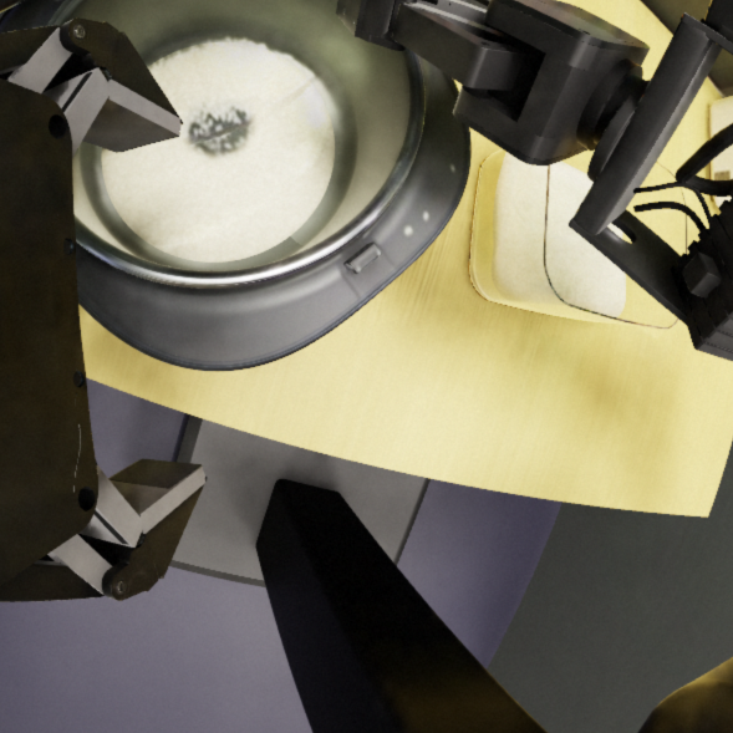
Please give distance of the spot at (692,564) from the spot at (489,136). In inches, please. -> 53.2 inches
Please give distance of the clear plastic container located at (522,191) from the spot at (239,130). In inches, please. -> 8.7 inches
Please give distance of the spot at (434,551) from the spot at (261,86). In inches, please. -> 53.0 inches
